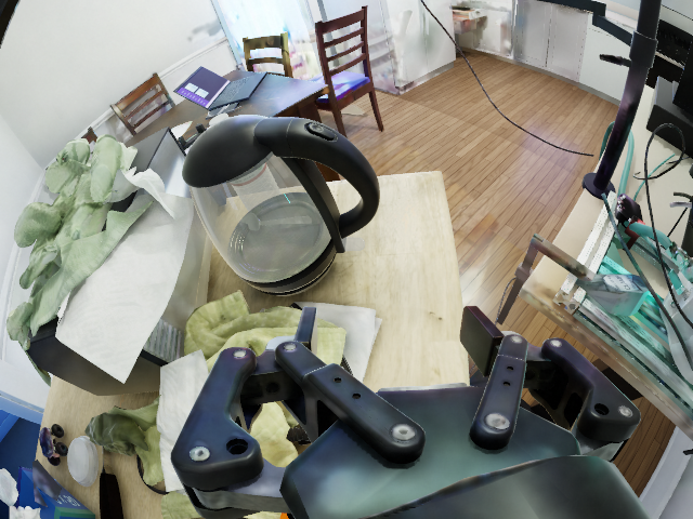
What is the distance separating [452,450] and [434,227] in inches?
15.36

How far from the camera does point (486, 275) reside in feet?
4.443

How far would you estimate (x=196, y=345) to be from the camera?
0.320m

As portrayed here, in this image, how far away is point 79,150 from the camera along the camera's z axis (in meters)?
0.257

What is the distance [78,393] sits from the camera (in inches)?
15.54

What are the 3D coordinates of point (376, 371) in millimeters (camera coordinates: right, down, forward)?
(34, 126, 335)

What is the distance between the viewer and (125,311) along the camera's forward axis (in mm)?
225

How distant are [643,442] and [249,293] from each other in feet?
5.203

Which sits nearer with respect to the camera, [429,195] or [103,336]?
[103,336]

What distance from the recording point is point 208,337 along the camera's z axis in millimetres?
329

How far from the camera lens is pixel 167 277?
10.63 inches

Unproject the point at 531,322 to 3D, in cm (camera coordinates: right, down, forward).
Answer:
(80.1, 27.5, 117.4)

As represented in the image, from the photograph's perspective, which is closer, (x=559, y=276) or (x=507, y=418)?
(x=507, y=418)

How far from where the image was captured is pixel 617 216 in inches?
15.34

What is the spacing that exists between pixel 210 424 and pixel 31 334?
348mm

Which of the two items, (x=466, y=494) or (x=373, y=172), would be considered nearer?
(x=466, y=494)

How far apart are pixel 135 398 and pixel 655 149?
1.258 metres

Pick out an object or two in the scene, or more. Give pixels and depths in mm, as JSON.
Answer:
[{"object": "pale green cloth", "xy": [57, 242], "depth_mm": 243}, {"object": "chair", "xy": [349, 87], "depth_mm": 1782}, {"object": "small dark toy car", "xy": [53, 455], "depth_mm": 298}, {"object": "white paper towel", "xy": [155, 260], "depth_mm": 269}, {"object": "kettle", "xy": [301, 228], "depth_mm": 330}, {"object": "laptop", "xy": [203, 94], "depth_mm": 1301}]
